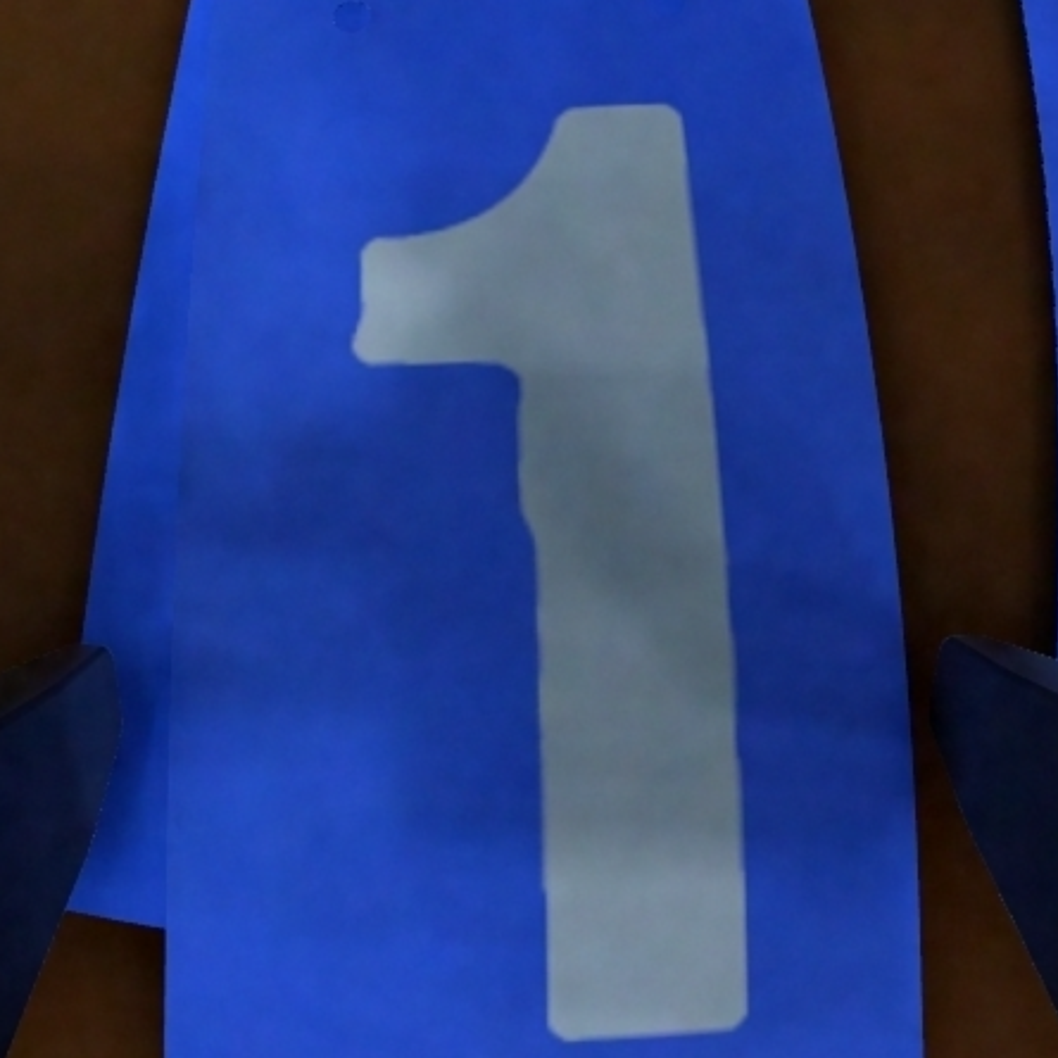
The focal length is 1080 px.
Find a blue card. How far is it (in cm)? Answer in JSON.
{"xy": [557, 821], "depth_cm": 10.5}
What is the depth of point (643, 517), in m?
0.12
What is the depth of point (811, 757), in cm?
10.5
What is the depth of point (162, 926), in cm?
10.4
